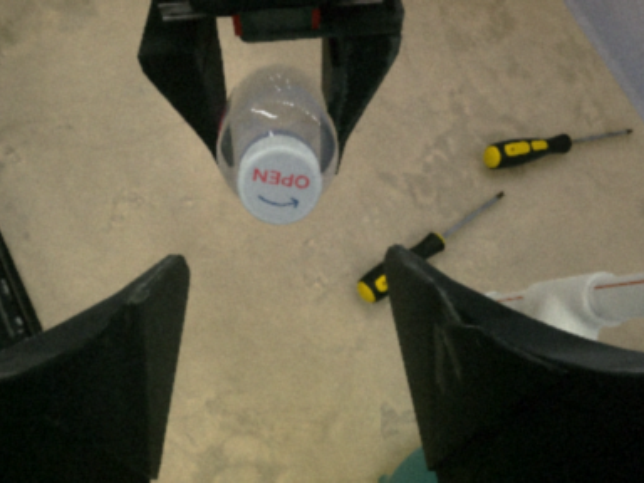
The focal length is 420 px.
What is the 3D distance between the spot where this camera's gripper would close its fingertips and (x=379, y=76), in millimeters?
82

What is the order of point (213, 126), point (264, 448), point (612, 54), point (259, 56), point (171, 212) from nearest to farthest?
point (213, 126) < point (264, 448) < point (171, 212) < point (259, 56) < point (612, 54)

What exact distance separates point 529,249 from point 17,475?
49.6cm

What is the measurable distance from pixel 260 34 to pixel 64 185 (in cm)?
33.5

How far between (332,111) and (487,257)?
336 millimetres

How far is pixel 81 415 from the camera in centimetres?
7.6

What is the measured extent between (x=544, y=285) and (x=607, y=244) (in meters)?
0.242

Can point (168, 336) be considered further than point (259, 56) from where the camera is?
No

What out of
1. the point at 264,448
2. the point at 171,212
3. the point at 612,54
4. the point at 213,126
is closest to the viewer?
the point at 213,126

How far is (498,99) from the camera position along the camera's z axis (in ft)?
1.660

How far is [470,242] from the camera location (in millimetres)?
462

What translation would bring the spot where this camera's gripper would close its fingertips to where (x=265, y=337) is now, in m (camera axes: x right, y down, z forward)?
(-0.042, 0.092, 0.259)

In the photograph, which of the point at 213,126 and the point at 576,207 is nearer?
the point at 213,126

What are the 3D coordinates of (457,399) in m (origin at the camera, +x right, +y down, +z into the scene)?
(0.029, 0.034, 0.093)

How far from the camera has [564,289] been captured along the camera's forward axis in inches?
11.45

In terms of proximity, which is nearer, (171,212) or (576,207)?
(171,212)

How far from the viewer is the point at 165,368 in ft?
0.396

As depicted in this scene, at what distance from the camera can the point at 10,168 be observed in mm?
382

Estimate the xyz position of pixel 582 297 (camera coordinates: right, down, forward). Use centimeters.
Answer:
(16.1, 3.5, 27.3)

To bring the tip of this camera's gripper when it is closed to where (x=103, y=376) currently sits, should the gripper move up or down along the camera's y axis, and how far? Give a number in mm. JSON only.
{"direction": "down", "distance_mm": 27}

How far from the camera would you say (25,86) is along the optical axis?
0.401 metres

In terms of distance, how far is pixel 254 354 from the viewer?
39.4cm

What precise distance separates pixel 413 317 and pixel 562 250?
1.420 ft

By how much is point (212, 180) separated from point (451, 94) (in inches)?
11.55

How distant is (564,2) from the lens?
0.576m

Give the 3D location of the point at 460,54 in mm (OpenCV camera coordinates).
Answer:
(162, -222, 509)

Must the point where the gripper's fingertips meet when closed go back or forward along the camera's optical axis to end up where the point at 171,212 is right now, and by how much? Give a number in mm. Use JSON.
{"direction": "forward", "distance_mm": 265}
